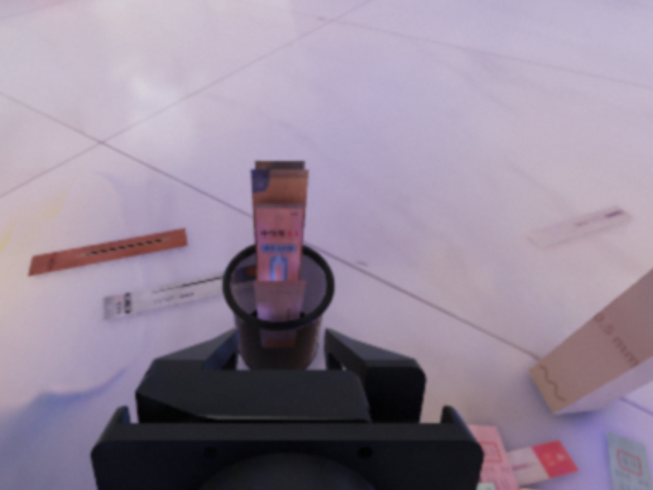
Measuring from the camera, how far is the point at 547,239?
1.705 feet

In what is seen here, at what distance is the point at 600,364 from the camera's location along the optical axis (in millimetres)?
311

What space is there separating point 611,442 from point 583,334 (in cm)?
10.4

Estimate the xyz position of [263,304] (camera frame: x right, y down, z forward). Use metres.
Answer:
(-0.049, 0.044, 0.248)

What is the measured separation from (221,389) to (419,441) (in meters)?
0.057

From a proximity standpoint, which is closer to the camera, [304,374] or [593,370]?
[304,374]

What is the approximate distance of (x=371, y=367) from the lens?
122 mm

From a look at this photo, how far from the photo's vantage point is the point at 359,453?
0.096m

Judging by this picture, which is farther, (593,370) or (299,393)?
(593,370)

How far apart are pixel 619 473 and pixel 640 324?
0.139 meters

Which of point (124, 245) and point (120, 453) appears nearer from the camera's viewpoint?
point (120, 453)

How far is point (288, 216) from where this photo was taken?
0.780ft

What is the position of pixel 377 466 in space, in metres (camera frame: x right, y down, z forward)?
(0.011, 0.059, 0.097)

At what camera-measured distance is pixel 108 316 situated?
0.355 m

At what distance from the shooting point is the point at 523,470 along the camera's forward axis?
12.42 inches

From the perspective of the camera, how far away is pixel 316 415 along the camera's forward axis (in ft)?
0.327
